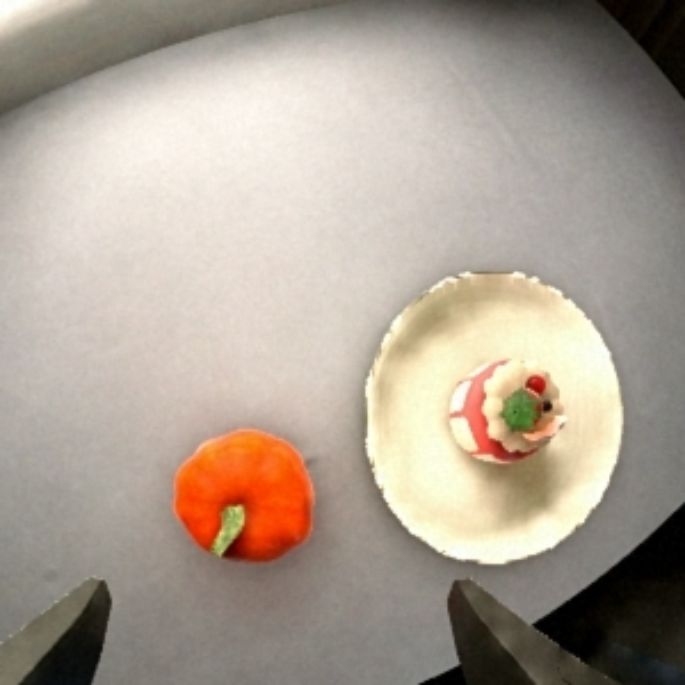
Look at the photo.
Q: How much more must the gripper move forward for its fingers to be level with pixel (339,174)?
A: 284 mm more.
Q: Am I closer to the cake or to pixel (521,215)?
A: That would be the cake.
Q: hmm, the plate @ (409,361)... left of my hand or right?
A: It's right for the plate.
Q: Estimate the distance between the fingertips and the orange pumpkin.
A: 123 mm away.
Q: Tell me the sideways offset of pixel (339,174) relative to the end effector.
A: That's 47 mm to the right.
Q: vertical distance from gripper axis to pixel (339,174) (end-effector frame)?
A: Target offset 118 mm up.
Q: What's the depth to the plate?
A: That's 289 mm.
